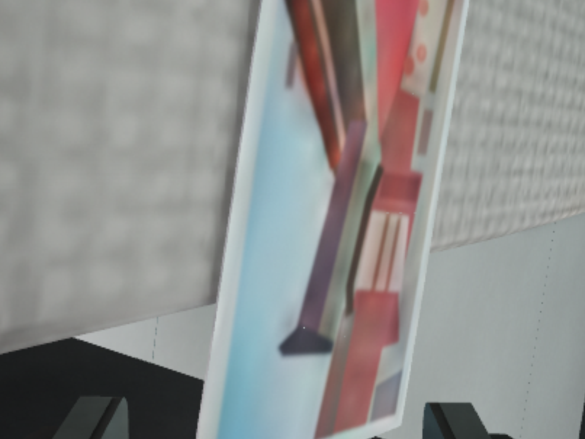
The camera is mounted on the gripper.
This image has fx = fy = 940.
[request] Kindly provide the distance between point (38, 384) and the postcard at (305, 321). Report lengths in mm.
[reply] Around 208 mm.
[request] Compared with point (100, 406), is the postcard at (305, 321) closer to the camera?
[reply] No.
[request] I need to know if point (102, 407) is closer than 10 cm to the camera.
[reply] No.
